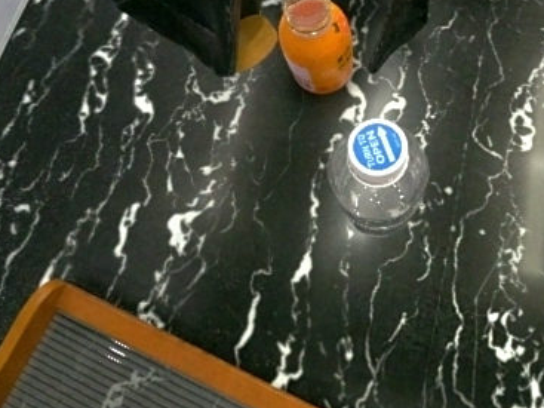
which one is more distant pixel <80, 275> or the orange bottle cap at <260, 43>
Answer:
Pixel <80, 275> is deeper.
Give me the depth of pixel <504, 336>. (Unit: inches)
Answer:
14.2 inches, roughly.
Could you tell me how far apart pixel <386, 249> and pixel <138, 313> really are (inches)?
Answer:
Estimated: 9.3 inches.
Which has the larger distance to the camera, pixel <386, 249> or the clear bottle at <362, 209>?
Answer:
It's pixel <386, 249>.
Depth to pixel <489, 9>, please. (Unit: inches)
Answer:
About 15.8 inches.
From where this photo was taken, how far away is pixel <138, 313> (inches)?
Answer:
Roughly 17.5 inches from the viewpoint.
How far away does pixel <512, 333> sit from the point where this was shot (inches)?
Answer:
Close to 14.1 inches.
